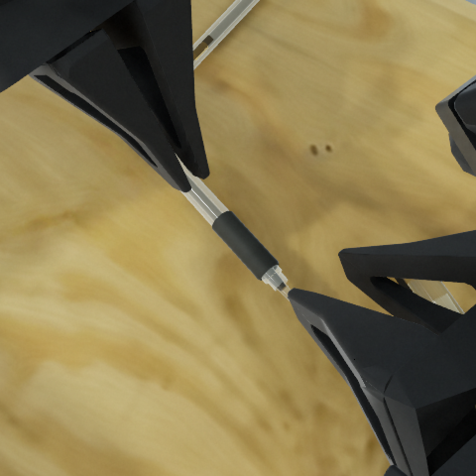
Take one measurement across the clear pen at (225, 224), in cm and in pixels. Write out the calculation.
True size ≈ 1.1 cm
Opposite edges: (216, 233), (235, 215)
Size in pixels = √((235 - 216)² + (233 - 215)²) = 26 px
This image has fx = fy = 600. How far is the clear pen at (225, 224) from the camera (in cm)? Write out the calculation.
Depth = focal length × true size / size in pixels = 600 × 1.1 / 26 = 25.4 cm
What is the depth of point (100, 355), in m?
0.264
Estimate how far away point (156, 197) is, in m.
0.295
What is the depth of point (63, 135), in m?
0.313
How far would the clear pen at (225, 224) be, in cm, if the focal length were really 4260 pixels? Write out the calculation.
Depth = focal length × true size / size in pixels = 4260 × 1.1 / 26 = 180.2 cm
